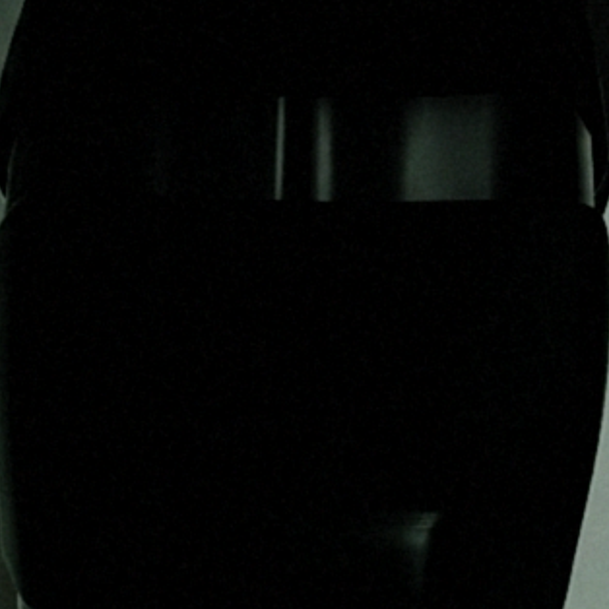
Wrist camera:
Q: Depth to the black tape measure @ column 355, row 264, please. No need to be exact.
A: The camera is separated from the black tape measure @ column 355, row 264 by 5 cm.
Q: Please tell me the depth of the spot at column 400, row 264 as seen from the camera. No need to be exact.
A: Along the camera's viewing axis, the spot at column 400, row 264 is 5 cm out.
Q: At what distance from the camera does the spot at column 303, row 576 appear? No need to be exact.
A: Judging by eye, the spot at column 303, row 576 is 5 cm from the camera.
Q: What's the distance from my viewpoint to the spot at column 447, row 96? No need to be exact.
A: The spot at column 447, row 96 has a depth from the camera of 6 cm.
